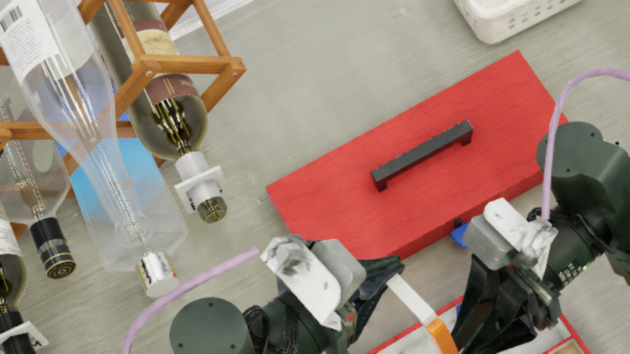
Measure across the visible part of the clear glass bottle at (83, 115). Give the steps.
True size ~ 6.8 cm
Edge pixels: (49, 132), (114, 102)
Size in pixels = sqrt((114 - 49)**2 + (132 - 102)**2) = 72 px
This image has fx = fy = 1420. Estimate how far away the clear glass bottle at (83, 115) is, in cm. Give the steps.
Distance from the camera = focal length * true size / size in pixels = 1420 * 6.8 / 72 = 134.1 cm
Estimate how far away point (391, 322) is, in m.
1.476
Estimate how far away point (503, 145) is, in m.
1.497
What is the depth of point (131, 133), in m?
1.468
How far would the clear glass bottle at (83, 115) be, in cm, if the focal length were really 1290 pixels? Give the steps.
Distance from the camera = focal length * true size / size in pixels = 1290 * 6.8 / 72 = 121.8 cm
